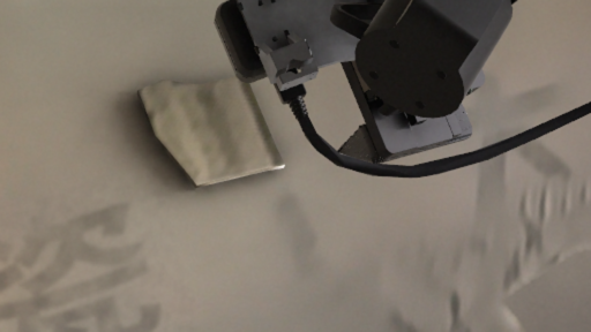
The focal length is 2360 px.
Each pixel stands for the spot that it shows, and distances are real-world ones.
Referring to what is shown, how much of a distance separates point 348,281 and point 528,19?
0.200 meters

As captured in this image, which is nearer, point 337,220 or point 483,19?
point 483,19

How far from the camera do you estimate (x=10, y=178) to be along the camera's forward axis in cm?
134.8

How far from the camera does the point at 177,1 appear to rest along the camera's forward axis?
1.399 meters

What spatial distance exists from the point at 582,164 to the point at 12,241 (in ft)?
1.125

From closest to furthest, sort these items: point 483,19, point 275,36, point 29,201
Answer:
1. point 483,19
2. point 275,36
3. point 29,201

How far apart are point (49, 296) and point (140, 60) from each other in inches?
5.98

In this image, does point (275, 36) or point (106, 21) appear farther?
point (106, 21)

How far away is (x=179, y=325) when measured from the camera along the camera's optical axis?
1351mm

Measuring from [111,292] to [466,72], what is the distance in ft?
1.098

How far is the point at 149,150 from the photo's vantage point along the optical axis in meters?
1.372

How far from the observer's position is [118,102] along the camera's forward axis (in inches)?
54.14

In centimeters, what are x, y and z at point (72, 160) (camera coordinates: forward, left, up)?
(136.0, 12.9, 0.3)

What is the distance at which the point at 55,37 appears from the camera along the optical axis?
1376 millimetres

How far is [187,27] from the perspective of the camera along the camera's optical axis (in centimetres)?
139.6

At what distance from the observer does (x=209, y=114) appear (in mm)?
1373

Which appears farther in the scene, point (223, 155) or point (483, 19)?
point (223, 155)

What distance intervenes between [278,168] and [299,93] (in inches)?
7.51

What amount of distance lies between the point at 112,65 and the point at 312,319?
0.190 metres

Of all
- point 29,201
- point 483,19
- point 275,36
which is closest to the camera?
point 483,19

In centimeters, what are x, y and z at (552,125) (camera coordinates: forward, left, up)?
(119.8, -13.1, 2.1)

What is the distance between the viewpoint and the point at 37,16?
137.6 centimetres

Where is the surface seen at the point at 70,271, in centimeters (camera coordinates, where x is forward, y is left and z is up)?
(134.7, 12.8, -6.0)
